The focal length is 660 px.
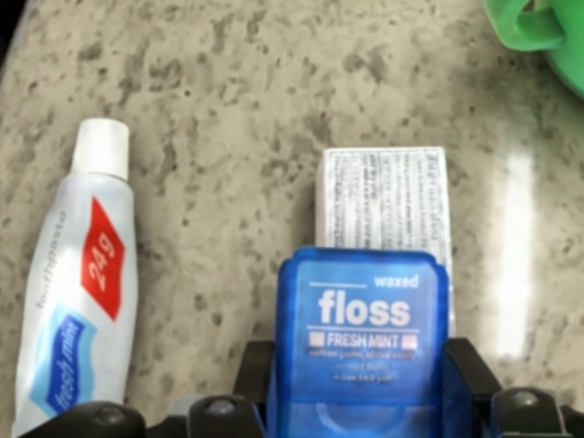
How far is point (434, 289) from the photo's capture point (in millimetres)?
149

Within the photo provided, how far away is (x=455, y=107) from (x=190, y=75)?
91 millimetres

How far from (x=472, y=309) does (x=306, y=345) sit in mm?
71

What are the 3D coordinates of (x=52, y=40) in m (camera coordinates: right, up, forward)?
(-0.090, 0.064, 0.226)

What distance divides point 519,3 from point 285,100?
0.086 metres

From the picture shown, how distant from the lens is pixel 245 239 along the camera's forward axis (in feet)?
0.671

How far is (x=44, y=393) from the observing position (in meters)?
0.173

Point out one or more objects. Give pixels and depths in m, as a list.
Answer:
- blue floss [344,386]: 0.145 m

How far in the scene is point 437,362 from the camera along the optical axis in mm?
145

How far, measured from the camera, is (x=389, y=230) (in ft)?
0.565

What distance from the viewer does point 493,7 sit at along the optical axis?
6.60 inches

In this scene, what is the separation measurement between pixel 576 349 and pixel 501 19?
10.4 centimetres

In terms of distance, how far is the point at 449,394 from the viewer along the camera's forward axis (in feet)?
0.434

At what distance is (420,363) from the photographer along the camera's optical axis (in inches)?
5.72

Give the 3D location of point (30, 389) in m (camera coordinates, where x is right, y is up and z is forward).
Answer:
(-0.073, -0.049, 0.171)
